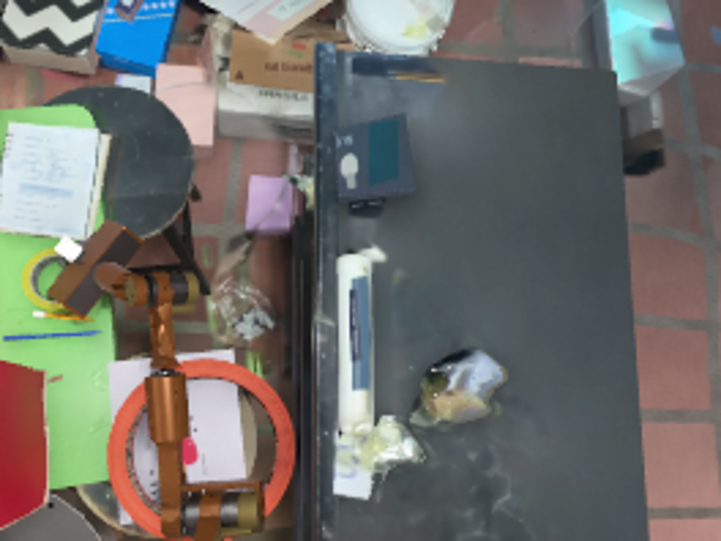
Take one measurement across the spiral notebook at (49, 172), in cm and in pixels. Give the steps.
Actual size ≈ 20.5 cm
Edge pixels: (43, 237), (55, 126)
Apparent size = √((55 − 43)² + (237 − 126)²) = 112 px
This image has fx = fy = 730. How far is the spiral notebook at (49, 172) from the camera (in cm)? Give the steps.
Depth = focal length × actual size / apparent size = 730 × 20.5 / 112 = 133.6 cm
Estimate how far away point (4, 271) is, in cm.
128.6
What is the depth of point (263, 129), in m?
2.070
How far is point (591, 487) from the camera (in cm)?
101.3
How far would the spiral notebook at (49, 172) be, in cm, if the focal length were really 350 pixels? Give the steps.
Depth = focal length × actual size / apparent size = 350 × 20.5 / 112 = 64.1 cm
